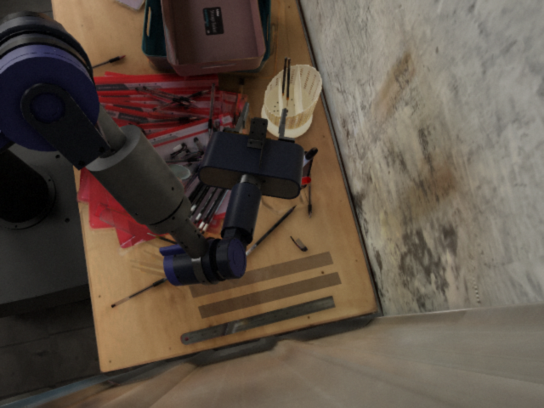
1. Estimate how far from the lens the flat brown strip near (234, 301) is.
40.3in
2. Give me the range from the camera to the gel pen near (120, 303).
39.6in
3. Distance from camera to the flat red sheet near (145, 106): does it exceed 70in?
no
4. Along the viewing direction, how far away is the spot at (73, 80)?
14.2in
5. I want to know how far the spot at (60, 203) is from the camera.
55.4in
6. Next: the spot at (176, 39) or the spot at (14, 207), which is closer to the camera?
the spot at (176, 39)
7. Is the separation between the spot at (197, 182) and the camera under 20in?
no
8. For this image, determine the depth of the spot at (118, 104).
43.8in
